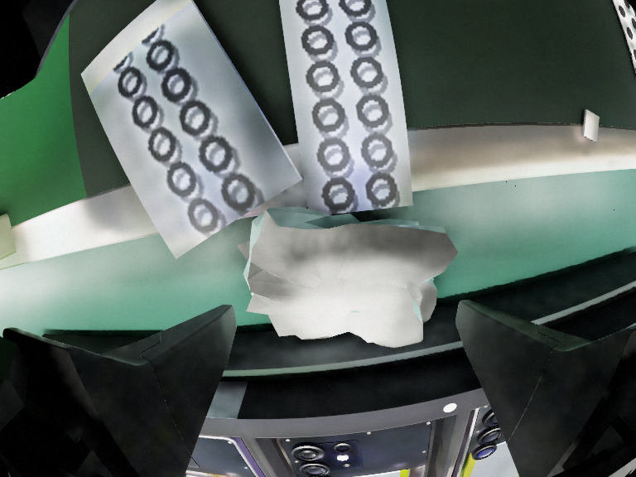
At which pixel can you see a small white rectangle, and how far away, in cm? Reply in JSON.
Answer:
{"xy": [589, 124], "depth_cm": 10.8}

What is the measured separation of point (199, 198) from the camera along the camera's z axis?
0.121 metres

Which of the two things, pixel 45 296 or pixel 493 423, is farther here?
pixel 45 296

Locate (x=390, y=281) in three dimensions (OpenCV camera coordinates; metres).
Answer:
(0.030, 0.018, 0.122)

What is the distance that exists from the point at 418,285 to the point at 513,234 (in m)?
0.066

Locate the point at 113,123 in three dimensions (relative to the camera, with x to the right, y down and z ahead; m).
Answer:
(-0.098, -0.055, 0.113)

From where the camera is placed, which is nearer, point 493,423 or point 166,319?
point 493,423

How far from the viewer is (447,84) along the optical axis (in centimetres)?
11.3

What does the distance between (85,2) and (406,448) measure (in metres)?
0.307

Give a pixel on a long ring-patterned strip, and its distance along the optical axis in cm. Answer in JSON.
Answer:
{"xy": [343, 96], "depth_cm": 11.5}

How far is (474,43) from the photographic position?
105 mm

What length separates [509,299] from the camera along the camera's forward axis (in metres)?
0.141

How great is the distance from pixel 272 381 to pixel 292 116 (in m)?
0.122

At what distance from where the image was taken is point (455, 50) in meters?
0.107

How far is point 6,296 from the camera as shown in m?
0.172

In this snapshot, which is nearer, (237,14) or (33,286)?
(237,14)

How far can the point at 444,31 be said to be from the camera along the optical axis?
10.5cm

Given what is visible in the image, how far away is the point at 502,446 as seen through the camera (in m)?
0.126

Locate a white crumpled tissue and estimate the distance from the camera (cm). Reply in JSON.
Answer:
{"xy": [374, 284], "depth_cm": 12.3}

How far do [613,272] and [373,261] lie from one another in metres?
0.173
